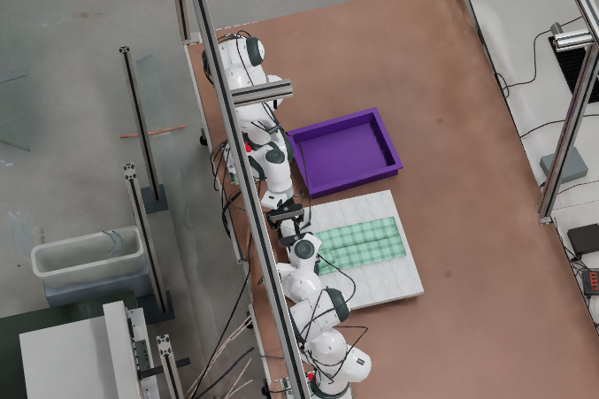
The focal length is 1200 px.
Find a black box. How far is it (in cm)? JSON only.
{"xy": [583, 243], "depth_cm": 456.1}
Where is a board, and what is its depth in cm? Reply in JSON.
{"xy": [372, 281], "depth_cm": 440.2}
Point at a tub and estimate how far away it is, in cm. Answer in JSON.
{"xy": [363, 143], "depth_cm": 479.6}
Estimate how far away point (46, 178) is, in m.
5.57
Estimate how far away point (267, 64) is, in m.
4.99
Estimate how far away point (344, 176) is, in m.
4.72
